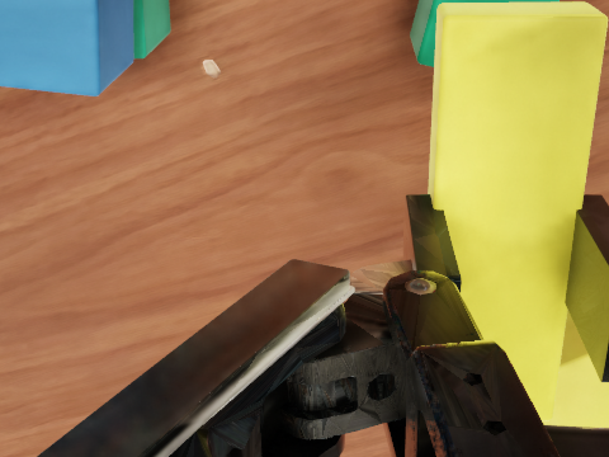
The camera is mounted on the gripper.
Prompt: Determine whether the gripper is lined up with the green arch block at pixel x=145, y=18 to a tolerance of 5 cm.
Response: no

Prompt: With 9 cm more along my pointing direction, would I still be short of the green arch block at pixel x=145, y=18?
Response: no

